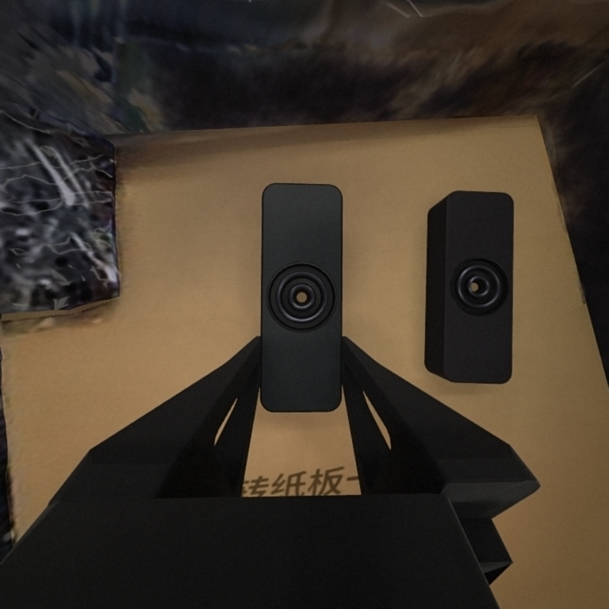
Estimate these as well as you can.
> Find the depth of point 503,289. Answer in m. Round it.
0.13 m
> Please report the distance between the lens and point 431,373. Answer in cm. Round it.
15 cm
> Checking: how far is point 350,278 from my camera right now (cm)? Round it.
15 cm
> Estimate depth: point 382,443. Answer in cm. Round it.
9 cm
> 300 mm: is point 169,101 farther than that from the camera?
no
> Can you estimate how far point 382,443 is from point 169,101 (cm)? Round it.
24 cm
